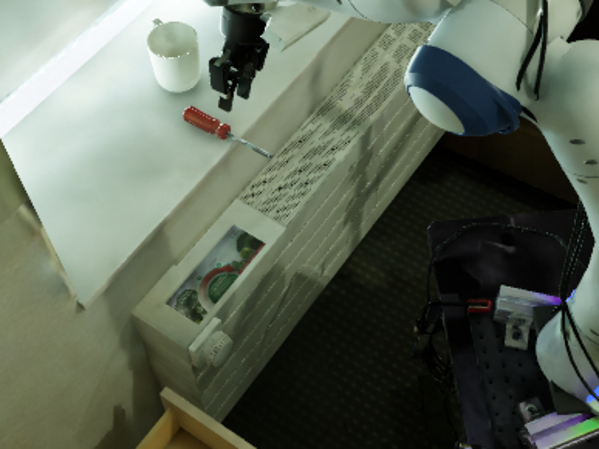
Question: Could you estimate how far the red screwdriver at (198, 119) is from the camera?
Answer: around 1.54 meters

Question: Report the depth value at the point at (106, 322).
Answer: around 1.49 meters

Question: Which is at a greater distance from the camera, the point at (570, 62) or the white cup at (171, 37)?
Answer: the white cup at (171, 37)

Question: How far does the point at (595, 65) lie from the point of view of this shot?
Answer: around 0.81 meters

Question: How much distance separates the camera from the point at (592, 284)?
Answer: around 1.10 meters

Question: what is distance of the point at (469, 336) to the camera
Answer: around 1.39 meters

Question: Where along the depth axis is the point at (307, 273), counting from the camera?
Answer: around 1.90 meters

